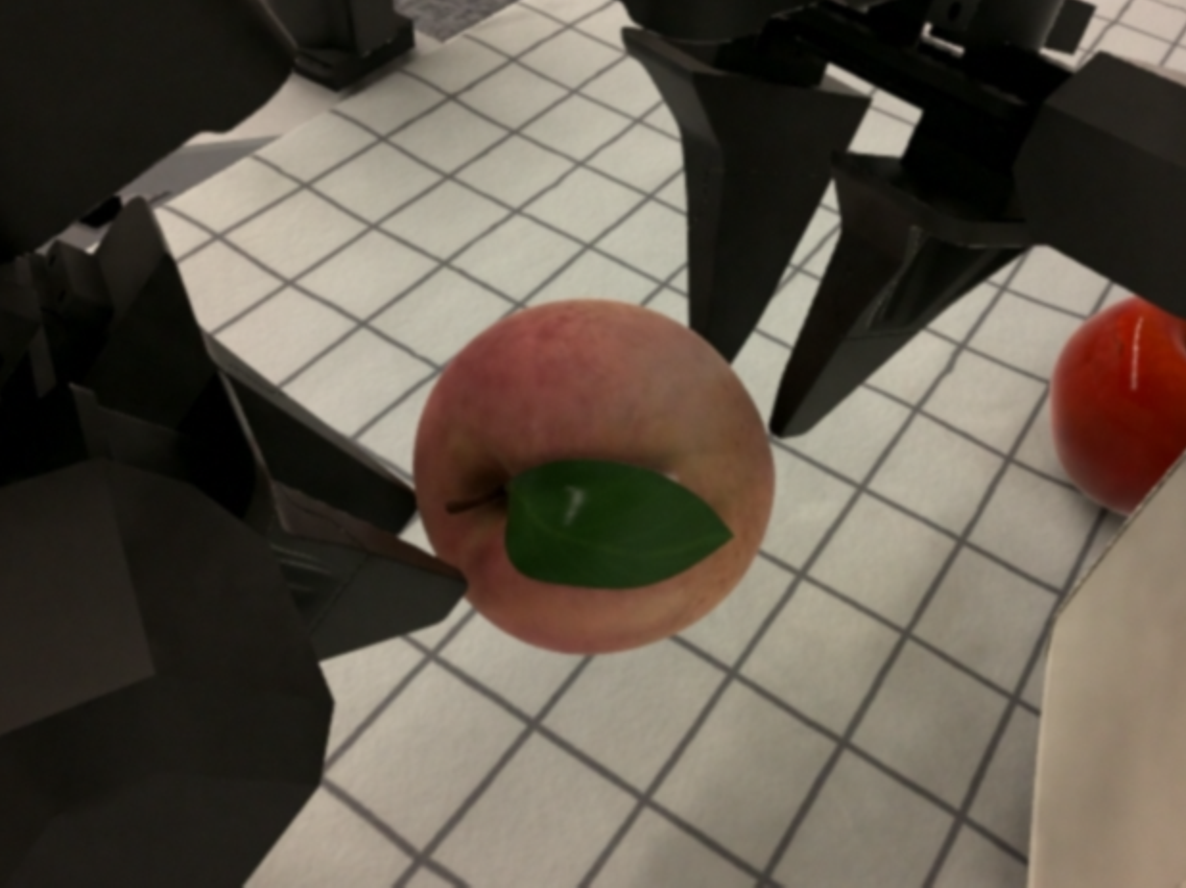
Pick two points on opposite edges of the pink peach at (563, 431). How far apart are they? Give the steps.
True size ≈ 7.2 cm
Edges: (492, 324), (692, 624)
Apparent size = √((692 − 492)² + (624 − 324)²) = 361 px
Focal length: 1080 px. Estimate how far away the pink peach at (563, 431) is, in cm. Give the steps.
Distance from the camera = focal length × true size ÷ apparent size = 1080 × 7.2 ÷ 361 = 21.5 cm
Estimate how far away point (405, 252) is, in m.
0.453
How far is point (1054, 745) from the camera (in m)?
0.277
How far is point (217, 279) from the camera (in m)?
0.429
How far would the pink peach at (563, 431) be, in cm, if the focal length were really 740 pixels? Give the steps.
Distance from the camera = focal length × true size ÷ apparent size = 740 × 7.2 ÷ 361 = 14.8 cm
